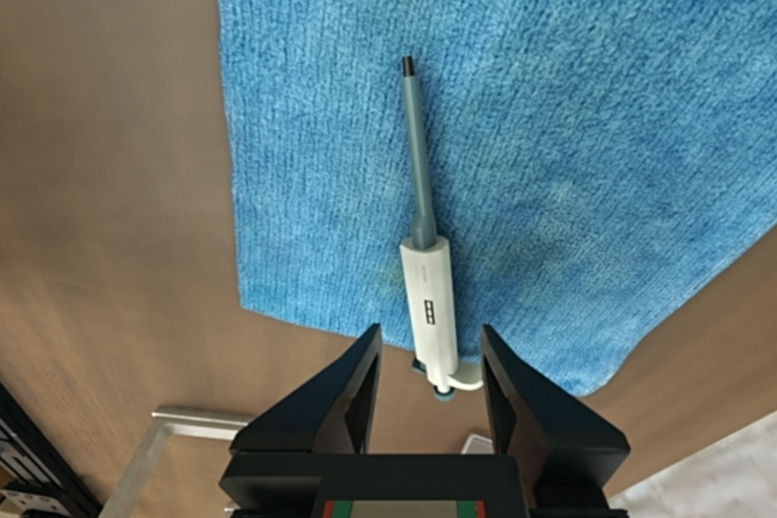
the point at x=44, y=168 sideways correction = left 231 millimeters
closest to end effector among the point at x=642, y=289 and the point at x=573, y=263 = the point at x=573, y=263
